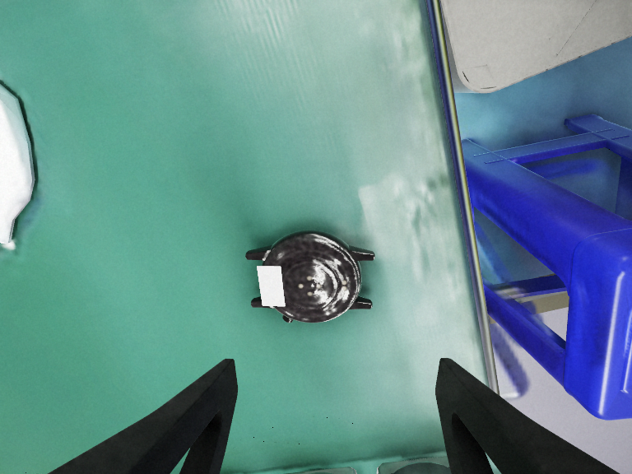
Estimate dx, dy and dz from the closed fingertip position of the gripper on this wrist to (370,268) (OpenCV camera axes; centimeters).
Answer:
(1.9, -2.8, 4.9)

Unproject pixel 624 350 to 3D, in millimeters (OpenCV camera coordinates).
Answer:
(361, 133, 400)

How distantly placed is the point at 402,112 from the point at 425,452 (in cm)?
19.1

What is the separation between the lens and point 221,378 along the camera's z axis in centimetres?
9.5

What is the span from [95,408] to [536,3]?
676mm

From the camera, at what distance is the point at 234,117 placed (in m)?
0.133

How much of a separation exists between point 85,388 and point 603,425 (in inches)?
59.77

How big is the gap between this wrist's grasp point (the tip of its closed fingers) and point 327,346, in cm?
6.9

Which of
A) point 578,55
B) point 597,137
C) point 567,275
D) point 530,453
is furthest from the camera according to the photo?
point 597,137

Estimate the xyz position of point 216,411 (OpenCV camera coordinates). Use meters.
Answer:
(-0.027, 0.047, 0.092)

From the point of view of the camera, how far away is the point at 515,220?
20.73 inches

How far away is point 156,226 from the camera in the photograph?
0.502 ft

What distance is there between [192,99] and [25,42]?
0.063m

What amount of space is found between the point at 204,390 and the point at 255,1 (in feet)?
0.405

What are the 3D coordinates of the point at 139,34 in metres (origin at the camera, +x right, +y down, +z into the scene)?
(-0.064, -0.073, 0.123)

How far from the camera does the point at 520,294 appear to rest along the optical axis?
759 mm

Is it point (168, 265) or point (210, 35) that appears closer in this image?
point (210, 35)

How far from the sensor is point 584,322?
1.386 feet

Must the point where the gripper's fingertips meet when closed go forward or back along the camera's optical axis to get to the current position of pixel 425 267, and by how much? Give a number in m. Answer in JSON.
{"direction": "forward", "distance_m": 0.047}

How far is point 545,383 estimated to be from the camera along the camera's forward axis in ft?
3.504

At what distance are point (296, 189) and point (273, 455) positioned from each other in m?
0.169

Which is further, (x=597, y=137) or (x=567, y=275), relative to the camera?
(x=597, y=137)

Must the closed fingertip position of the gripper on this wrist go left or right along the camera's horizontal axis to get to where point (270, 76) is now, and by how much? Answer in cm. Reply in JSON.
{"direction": "left", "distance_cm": 2.3}

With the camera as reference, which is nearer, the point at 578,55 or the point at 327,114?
the point at 327,114

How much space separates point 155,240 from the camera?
0.512 feet

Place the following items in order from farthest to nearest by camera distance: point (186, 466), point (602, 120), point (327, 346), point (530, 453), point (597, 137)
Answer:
point (602, 120) > point (597, 137) > point (327, 346) > point (186, 466) > point (530, 453)

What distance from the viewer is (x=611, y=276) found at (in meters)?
0.369
